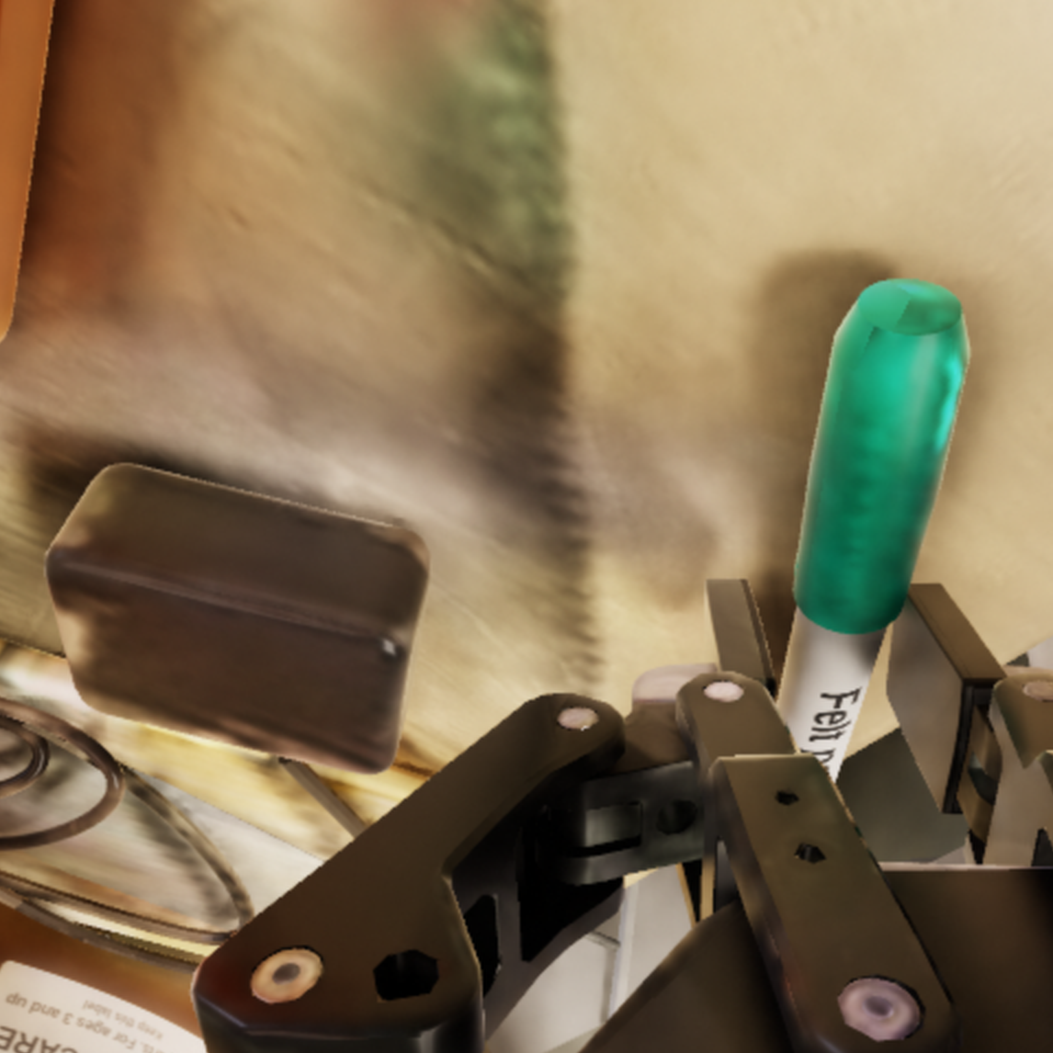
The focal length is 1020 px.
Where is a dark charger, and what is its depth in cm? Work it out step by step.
Pixel: (316, 626)
Edge pixels: (43, 571), (416, 660)
Span in the image = sqrt((416 - 43)^2 + (660 - 571)^2) = 383 px
Actual span: about 5.8 cm
Distance from the camera = focal length * actual span / span in the image = 1020 * 5.8 / 383 = 15.4 cm
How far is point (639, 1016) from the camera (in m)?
0.082
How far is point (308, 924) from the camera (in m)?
0.088
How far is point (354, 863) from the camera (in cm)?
9.6
